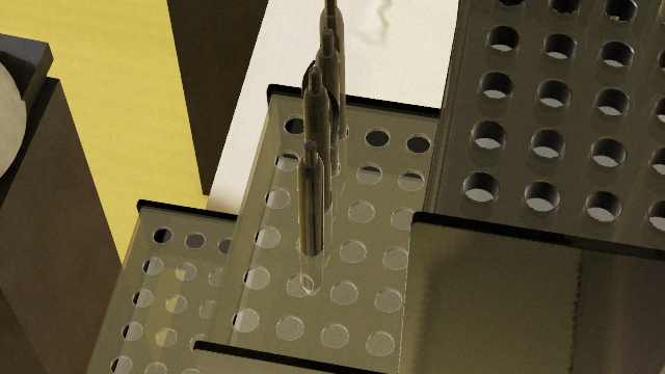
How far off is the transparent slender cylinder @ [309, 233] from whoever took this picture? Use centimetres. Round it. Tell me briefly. It's 48 cm away.
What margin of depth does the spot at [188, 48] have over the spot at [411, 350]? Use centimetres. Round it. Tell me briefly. 112 cm more distance.
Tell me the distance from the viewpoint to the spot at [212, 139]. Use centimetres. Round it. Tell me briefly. Somewhere near 173 cm.
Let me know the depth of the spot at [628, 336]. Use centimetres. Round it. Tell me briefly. 39 cm or so.
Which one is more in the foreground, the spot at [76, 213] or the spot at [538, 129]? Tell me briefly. Looks like the spot at [538, 129].
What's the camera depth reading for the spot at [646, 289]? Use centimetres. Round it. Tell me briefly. It's about 36 cm away.
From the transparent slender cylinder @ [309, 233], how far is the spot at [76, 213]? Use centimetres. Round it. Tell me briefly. My estimate is 44 cm.
